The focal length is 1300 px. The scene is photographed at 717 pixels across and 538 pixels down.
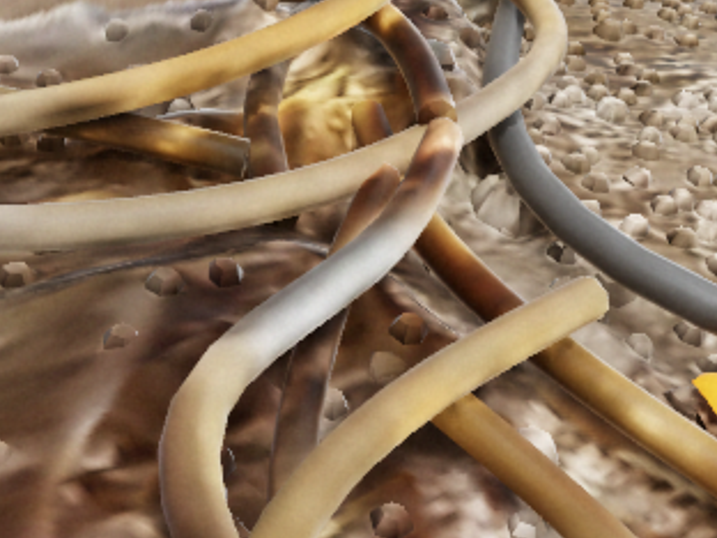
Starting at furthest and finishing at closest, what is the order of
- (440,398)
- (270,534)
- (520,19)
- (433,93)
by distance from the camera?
1. (520,19)
2. (433,93)
3. (440,398)
4. (270,534)

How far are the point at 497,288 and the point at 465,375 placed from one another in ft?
0.11

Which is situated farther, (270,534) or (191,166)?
(191,166)

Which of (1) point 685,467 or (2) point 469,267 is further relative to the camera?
(2) point 469,267

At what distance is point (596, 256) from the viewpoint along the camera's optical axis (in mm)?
230

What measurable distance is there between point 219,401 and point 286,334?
0.064 ft

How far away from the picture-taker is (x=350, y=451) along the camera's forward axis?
16.7 cm

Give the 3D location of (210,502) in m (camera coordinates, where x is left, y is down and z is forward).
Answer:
(0.017, 0.026, 0.147)

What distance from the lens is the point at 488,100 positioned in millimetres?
250

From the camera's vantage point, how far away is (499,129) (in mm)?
261

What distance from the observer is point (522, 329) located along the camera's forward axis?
0.639ft

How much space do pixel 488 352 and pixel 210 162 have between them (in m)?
0.08

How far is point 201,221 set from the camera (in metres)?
0.21

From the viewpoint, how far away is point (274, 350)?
178mm

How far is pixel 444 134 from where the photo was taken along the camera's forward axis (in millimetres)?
231

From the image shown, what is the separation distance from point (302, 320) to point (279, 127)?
0.08 m

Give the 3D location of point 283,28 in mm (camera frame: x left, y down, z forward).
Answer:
(14, -45, 245)
